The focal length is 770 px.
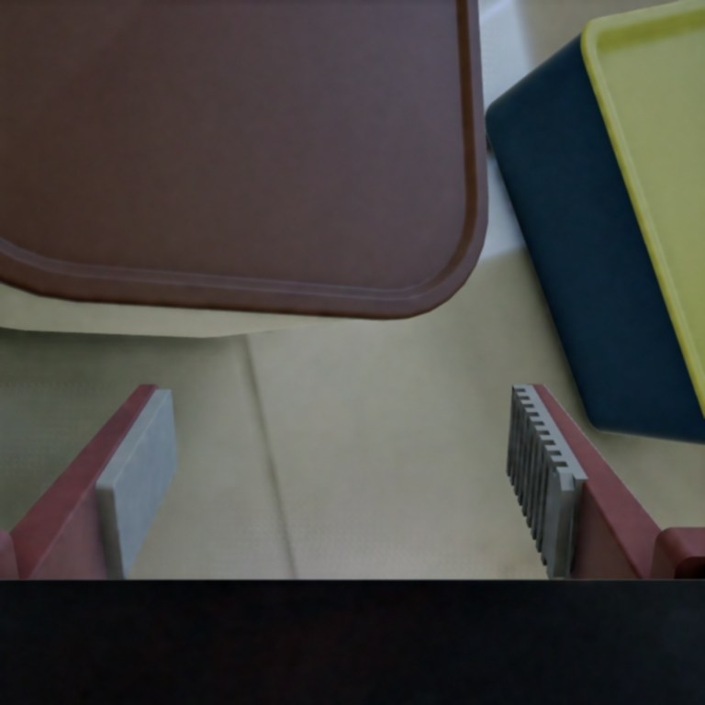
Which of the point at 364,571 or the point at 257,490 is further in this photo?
the point at 364,571

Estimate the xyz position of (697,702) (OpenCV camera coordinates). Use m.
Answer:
(0.027, 0.028, 0.061)

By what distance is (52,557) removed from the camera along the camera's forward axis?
4.08 inches

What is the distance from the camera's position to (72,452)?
31.8 centimetres

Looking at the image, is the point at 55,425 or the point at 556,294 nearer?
the point at 55,425

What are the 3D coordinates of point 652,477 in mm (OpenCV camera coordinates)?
(196, 82, 504)

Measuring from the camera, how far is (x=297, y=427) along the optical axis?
0.373 metres

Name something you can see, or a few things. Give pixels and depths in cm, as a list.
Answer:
- lidded box (577, 243): 42.8 cm

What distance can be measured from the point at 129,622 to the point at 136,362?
10.87 inches

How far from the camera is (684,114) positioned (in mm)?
426

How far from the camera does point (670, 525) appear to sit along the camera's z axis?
50.8 centimetres

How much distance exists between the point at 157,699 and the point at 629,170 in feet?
1.237

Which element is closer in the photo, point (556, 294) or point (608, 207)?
point (608, 207)

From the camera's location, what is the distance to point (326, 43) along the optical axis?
9.10 inches

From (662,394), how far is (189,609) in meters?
0.391

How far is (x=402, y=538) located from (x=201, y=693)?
13.56 inches

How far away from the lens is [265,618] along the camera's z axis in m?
0.071

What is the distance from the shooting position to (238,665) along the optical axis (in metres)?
0.065
